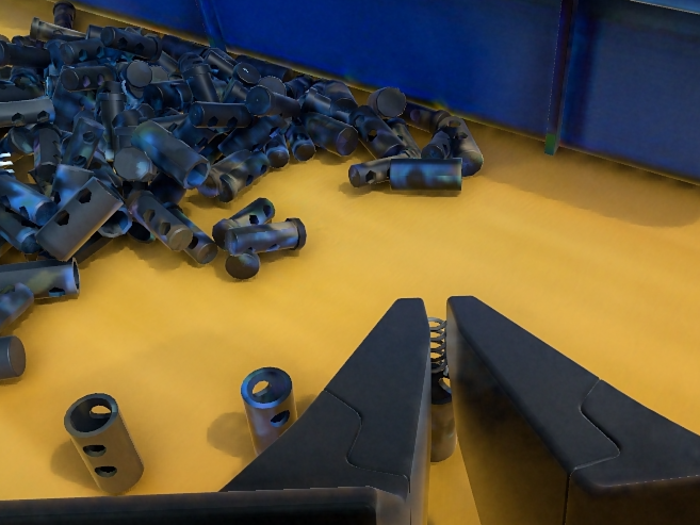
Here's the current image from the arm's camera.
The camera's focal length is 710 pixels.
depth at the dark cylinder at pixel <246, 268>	16 cm.
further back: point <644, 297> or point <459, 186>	Point <459, 186>.
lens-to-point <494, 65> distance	18 cm.
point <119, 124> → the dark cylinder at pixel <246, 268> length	6 cm.
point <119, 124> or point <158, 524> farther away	Point <119, 124>.
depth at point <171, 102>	20 cm.
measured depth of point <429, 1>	18 cm.
